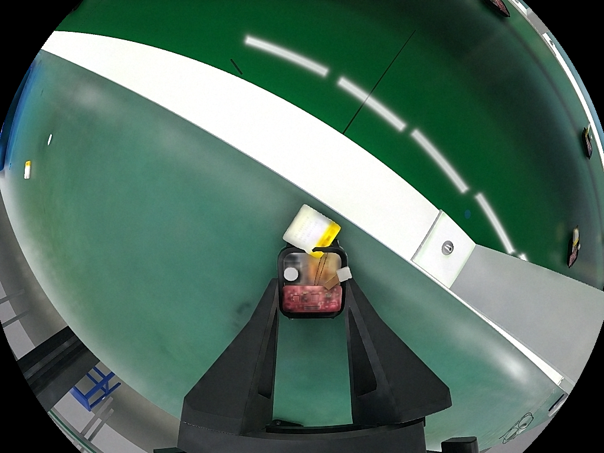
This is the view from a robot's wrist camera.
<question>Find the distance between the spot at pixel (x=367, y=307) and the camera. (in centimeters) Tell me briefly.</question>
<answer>Looks like 8.6 cm.</answer>
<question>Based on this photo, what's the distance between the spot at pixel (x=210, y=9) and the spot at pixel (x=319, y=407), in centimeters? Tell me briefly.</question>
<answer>Straight line: 35.6 cm.</answer>
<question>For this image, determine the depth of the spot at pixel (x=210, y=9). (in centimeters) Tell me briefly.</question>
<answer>Approximately 10.2 cm.</answer>
